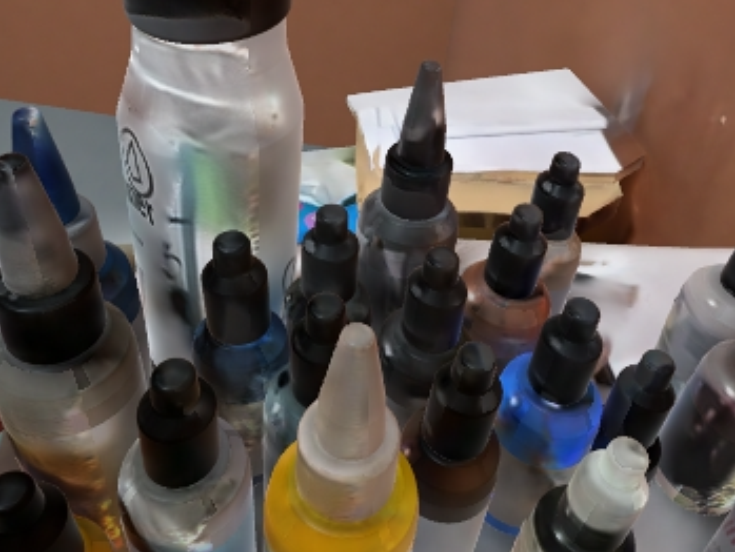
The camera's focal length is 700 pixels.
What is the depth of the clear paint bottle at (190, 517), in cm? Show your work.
Actual size ≈ 3.2 cm
Endpoints: (122, 522), (254, 513)
Size in the image = √((254 - 122)² + (522 - 513)²) = 132 px
Depth = focal length × actual size / size in the image = 700 × 3.2 / 132 = 17.0 cm
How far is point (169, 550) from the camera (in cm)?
16.2
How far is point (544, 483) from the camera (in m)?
0.202
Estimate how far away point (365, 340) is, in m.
0.122
